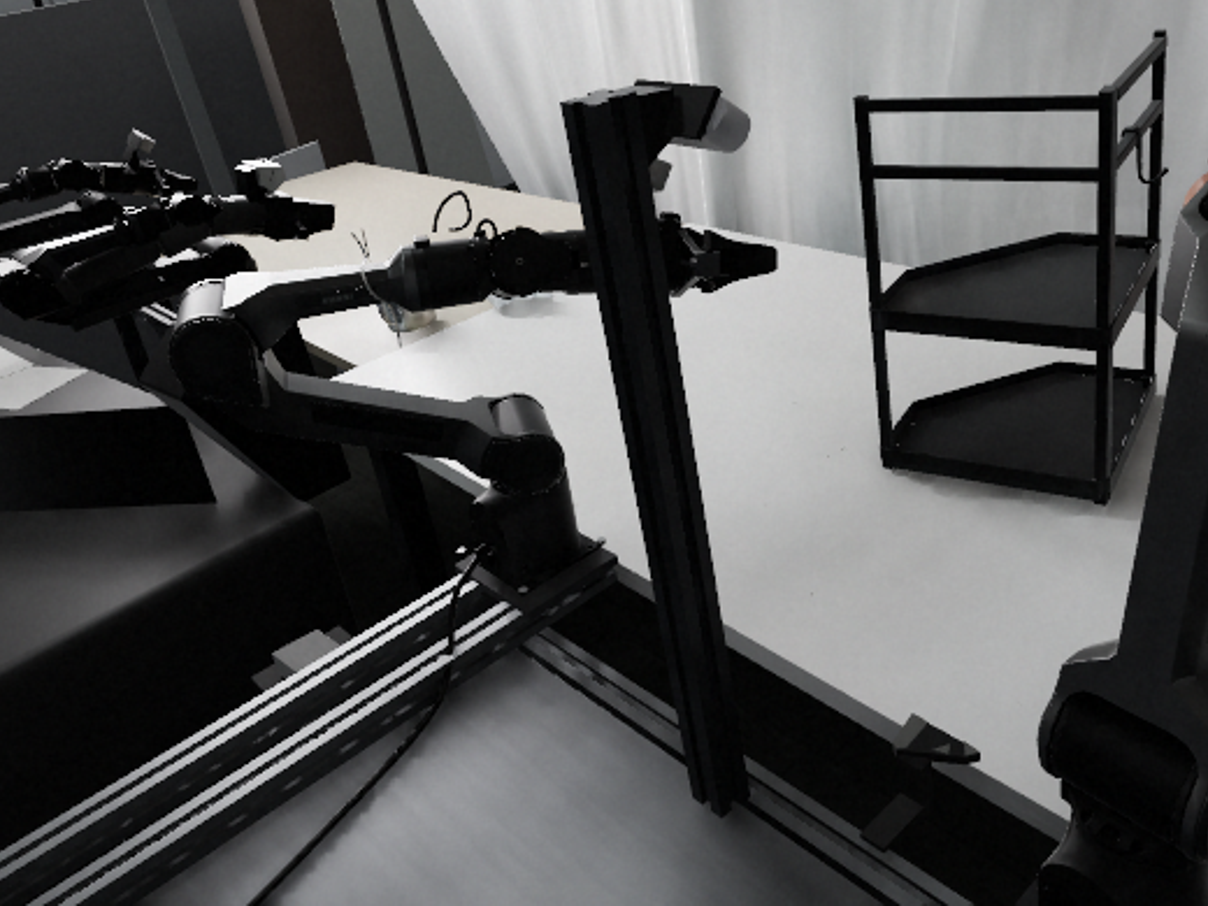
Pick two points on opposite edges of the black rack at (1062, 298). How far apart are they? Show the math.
Physical span ≈ 29.1 cm
Opposite edges: (866, 267), (1158, 267)
Span in the image = 1158 − 866 = 292 px
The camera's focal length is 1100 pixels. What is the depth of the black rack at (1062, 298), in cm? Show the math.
Depth = focal length × physical span / span in the image = 1100 × 29.1 / 292 = 109.6 cm
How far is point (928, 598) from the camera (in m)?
0.943
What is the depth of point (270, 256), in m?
2.205
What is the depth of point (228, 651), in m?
1.699
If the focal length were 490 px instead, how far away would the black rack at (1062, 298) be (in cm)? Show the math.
Depth = focal length × physical span / span in the image = 490 × 29.1 / 292 = 48.8 cm
